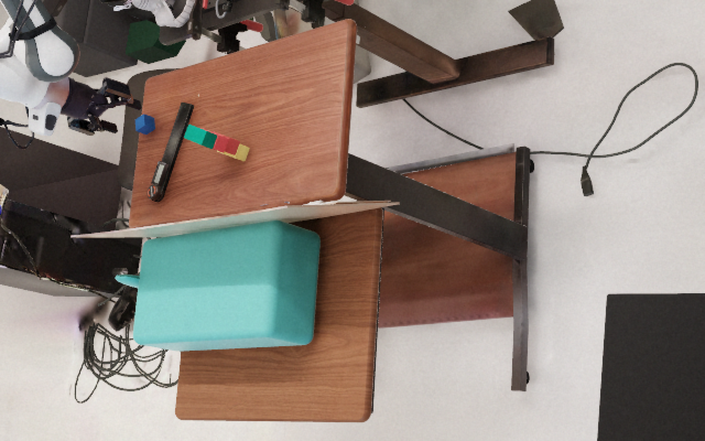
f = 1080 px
distance camera the thin upright board at x=250, y=218
[m] Digits only. -> 1.98
What's the distance to the turquoise box at x=252, y=262 from the camera position? [m] Digits only. -> 2.04
Please tell me whether pixel x=277, y=375 or pixel x=397, y=304 is farther from the camera. -> pixel x=397, y=304
